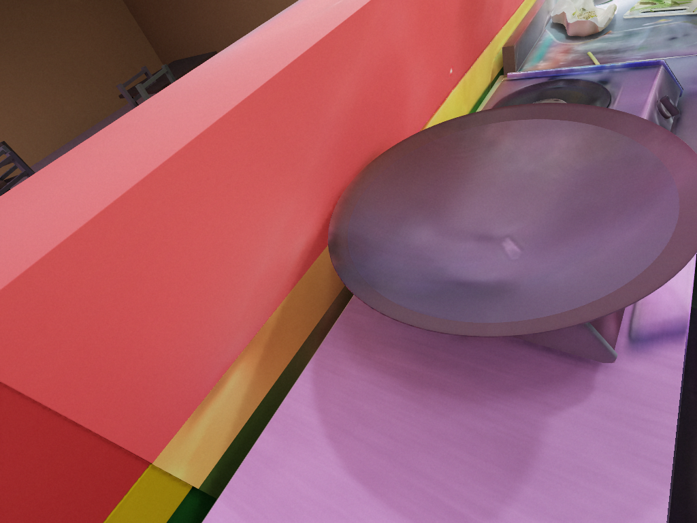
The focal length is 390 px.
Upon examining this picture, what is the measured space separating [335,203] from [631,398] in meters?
0.529

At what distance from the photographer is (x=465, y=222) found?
0.672 m

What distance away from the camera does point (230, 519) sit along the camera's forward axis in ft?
1.844

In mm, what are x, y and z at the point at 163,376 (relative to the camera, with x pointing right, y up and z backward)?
(-243, -151, -516)

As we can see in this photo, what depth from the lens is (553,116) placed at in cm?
69.8

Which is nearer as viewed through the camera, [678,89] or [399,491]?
[399,491]

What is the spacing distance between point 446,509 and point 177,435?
1.220ft

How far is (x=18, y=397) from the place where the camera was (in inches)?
15.54

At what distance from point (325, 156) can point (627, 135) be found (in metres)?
0.473

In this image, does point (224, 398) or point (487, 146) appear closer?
point (224, 398)

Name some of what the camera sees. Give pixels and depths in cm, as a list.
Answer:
- open plastic bag [560, 16]: 129.4 cm
- cutting board [693, 5]: 112.7 cm
- wok [431, 246]: 64.6 cm

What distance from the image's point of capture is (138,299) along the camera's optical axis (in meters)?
0.470

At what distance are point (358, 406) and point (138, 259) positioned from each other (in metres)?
0.382

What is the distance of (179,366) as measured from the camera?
0.533 meters

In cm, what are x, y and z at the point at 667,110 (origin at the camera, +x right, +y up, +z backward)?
(61.6, 29.1, -76.0)

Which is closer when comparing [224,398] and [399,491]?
[399,491]

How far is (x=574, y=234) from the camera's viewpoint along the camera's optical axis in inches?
21.99

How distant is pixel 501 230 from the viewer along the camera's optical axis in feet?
2.080
